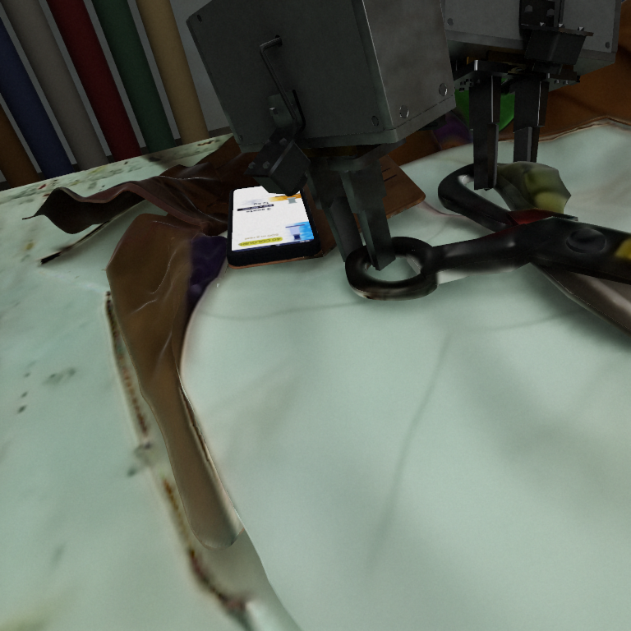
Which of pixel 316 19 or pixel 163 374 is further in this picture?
pixel 163 374

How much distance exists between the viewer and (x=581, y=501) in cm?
18.4

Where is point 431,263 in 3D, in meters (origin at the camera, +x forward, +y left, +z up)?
(0.274, -0.070, 0.032)

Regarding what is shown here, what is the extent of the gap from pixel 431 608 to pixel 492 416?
0.289ft

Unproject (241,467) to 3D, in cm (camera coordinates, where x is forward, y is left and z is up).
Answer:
(24.4, 4.0, -8.2)

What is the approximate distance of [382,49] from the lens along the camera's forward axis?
7.20 inches

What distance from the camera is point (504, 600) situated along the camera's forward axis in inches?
7.03

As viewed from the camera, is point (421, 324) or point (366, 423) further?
point (421, 324)

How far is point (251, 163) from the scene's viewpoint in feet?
0.820

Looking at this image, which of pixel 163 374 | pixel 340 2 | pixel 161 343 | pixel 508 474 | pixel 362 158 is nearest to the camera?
pixel 340 2

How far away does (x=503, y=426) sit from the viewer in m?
0.215

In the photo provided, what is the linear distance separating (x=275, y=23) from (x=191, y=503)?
0.826 feet

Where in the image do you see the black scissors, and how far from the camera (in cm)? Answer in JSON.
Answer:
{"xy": [564, 251], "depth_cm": 24.2}

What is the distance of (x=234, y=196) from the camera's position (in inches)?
18.55

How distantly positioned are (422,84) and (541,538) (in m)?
0.198

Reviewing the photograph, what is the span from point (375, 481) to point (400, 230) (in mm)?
216

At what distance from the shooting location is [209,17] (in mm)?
253

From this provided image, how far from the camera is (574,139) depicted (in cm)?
39.8
